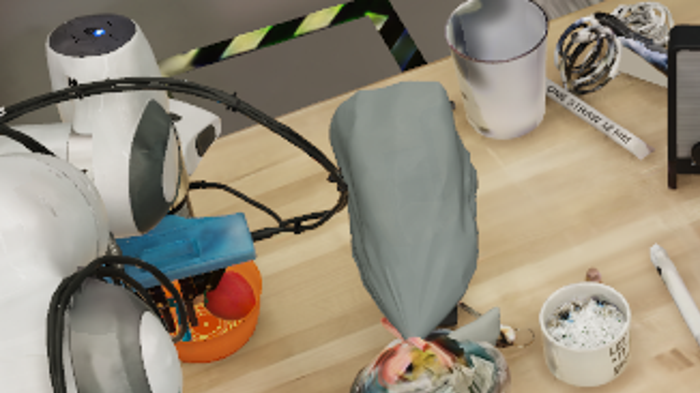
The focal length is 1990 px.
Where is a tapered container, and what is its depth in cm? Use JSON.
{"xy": [486, 39], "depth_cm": 197.4}
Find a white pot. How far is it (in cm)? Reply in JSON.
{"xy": [604, 344], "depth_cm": 171.4}
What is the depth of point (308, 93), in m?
3.510
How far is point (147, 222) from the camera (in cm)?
153.9
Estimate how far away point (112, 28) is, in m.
1.555
